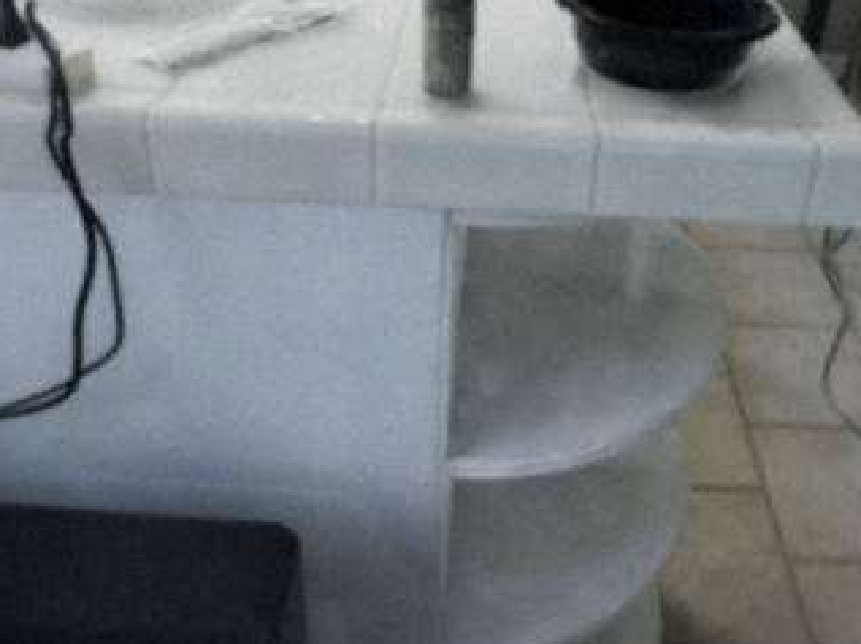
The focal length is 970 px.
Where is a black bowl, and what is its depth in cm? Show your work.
Location: (672, 50)
Edge pixels: (571, 20), (757, 43)
Apparent size = sqrt((757 - 571)^2 + (43 - 20)^2) = 187 px
Physical size: about 13.9 cm
Depth = focal length * physical size / apparent size = 970 * 13.9 / 187 = 72.1 cm
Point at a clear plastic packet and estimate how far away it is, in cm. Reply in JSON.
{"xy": [301, 14], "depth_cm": 80.7}
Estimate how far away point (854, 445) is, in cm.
176.7
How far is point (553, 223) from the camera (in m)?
0.71
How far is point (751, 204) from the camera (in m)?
0.69
